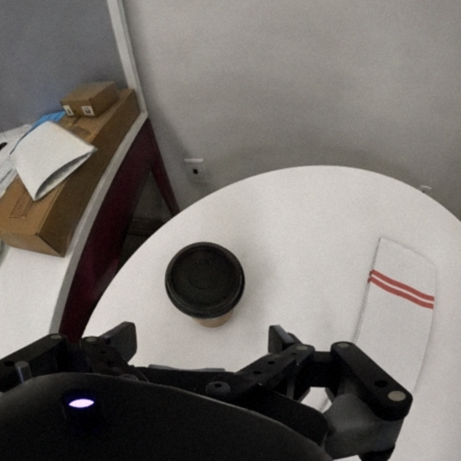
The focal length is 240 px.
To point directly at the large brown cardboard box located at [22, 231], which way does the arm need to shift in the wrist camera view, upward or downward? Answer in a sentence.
Move the hand up.
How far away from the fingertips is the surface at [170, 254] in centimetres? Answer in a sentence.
It measures 21.3 centimeters.
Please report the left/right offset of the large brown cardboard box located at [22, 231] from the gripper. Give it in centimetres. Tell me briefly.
Around 31.1 centimeters left.
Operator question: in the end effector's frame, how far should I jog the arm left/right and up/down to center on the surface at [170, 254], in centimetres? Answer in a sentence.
Move 6.5 centimeters left and 5.5 centimeters up.
